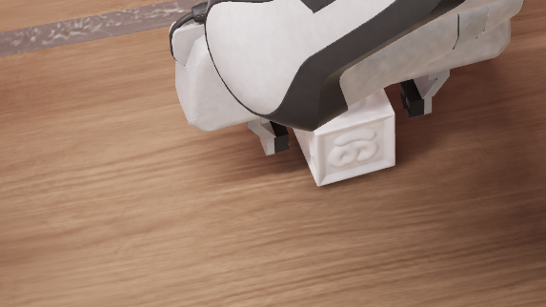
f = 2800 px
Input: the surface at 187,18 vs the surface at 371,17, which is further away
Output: The surface at 187,18
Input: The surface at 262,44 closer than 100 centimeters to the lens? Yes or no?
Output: No
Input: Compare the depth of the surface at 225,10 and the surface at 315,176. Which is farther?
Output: The surface at 315,176
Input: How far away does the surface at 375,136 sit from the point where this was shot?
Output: 171 centimeters
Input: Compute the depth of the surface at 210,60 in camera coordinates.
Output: 161 centimeters
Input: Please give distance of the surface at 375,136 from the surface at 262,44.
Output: 29 centimeters
